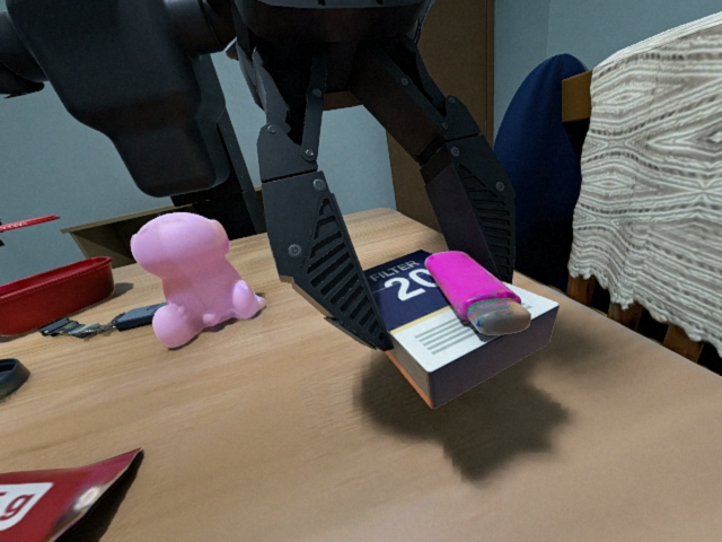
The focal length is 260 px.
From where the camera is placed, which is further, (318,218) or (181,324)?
(181,324)

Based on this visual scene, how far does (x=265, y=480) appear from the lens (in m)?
0.122

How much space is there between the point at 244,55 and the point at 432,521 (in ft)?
0.712

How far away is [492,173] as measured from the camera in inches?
4.98

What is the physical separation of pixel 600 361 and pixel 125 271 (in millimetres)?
764

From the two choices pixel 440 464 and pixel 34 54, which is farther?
pixel 34 54

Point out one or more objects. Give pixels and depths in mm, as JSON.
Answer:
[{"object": "pink toy dog", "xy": [200, 303], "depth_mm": 250}, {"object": "pink lighter", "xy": [487, 294], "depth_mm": 88}, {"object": "key fob", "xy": [141, 314], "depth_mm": 298}, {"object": "red container", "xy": [52, 293], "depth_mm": 356}]

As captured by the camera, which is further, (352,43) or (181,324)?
(181,324)

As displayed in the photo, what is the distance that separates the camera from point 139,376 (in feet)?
0.699

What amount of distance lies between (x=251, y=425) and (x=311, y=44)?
0.632ft

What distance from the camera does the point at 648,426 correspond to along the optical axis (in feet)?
0.366

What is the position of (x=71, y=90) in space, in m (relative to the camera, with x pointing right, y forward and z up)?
(-0.529, 0.478, 0.329)

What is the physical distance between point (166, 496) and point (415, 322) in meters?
0.145

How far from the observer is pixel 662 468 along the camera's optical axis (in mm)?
98

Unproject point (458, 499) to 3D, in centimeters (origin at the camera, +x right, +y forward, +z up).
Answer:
(3.8, 10.1, -8.9)

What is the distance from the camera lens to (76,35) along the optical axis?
1.463 ft

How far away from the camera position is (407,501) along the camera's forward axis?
4.09 inches

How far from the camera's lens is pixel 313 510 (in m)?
0.107
